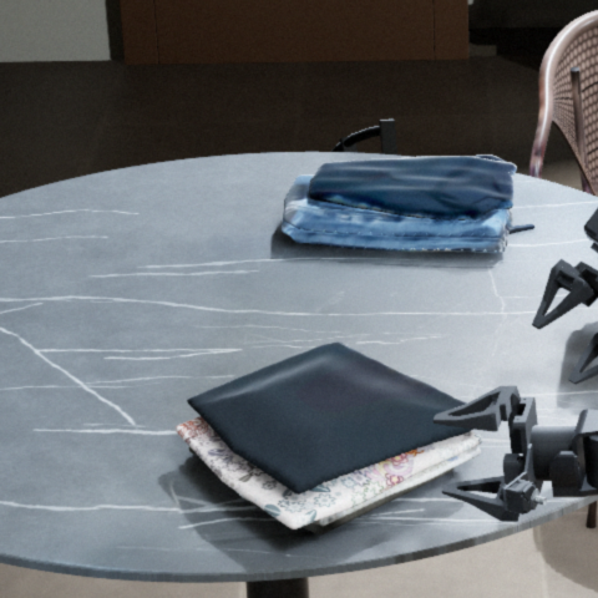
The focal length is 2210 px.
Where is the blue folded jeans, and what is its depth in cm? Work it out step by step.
Pixel: (424, 237)
Endpoints: (284, 206), (504, 232)
Span in pixels = √((504 − 284)² + (232 − 206)²) = 222 px
Actual span ≈ 32.8 cm
Depth = focal length × actual span ÷ span in pixels = 2210 × 32.8 ÷ 222 = 326.5 cm
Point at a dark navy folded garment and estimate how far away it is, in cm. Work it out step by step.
Pixel: (415, 194)
Endpoints: (308, 187), (514, 187)
Span in pixels = 514 − 308 = 206 px
Actual span ≈ 30.3 cm
Depth = focal length × actual span ÷ span in pixels = 2210 × 30.3 ÷ 206 = 325.1 cm
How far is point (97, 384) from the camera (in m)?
2.84
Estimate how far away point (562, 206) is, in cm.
336.1
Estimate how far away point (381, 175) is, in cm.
328.8
